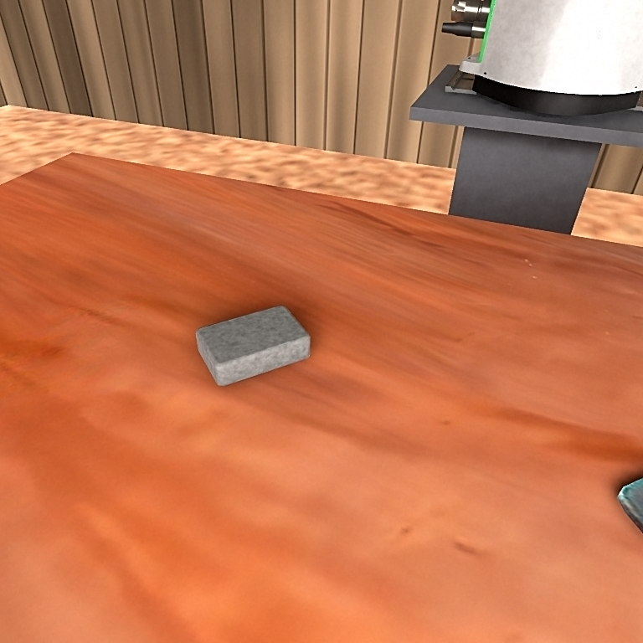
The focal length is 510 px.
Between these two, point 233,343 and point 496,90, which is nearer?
point 233,343

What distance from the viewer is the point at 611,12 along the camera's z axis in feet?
1.377

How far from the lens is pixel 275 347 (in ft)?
0.681

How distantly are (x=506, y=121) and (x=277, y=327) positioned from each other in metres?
0.365

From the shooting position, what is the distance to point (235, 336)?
21.2cm

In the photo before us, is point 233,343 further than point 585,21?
No

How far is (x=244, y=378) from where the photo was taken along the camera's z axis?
20.8 cm

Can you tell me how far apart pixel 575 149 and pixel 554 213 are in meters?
0.068

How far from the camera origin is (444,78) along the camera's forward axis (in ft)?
1.971

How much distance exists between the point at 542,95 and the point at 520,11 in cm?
7.5

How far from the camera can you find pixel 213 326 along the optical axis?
21.8 cm

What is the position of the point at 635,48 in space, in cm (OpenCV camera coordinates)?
(26.9, -23.4, 44.1)

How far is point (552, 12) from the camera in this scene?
0.431 metres

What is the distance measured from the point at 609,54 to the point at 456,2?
0.619 ft

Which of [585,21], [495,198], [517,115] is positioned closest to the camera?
[585,21]

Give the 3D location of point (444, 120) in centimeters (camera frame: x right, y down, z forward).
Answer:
(11.6, -19.1, 48.7)

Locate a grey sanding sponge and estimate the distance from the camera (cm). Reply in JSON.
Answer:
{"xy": [228, 339], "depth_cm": 21.1}

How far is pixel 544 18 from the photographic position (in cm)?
43.6
